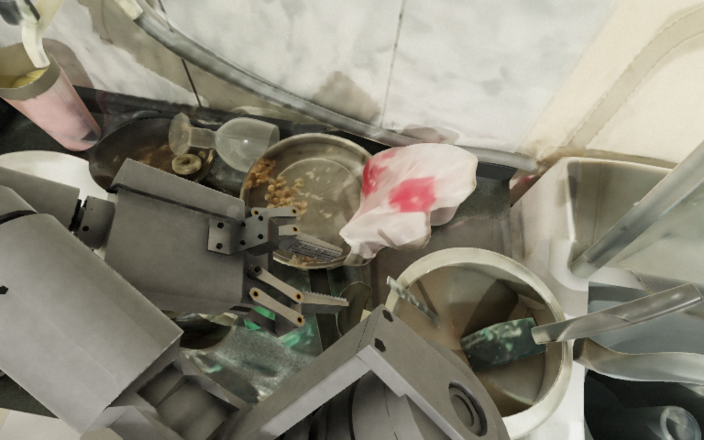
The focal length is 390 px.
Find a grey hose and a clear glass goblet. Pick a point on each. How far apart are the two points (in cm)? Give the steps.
Grey hose: pixel (262, 93), depth: about 60.1 cm
Clear glass goblet: pixel (228, 139), depth: about 62.0 cm
Difference in the image plane: about 8.9 cm
Depth difference = 62.0 - 60.1 = 1.9 cm
Straight-line distance = sqrt(difference in the image plane^2 + depth difference^2) = sqrt(8.9^2 + 1.9^2) = 9.1 cm
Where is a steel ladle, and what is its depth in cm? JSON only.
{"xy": [408, 294], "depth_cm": 41.5}
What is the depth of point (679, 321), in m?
0.605
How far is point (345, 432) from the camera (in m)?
0.142
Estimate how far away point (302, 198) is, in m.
0.584
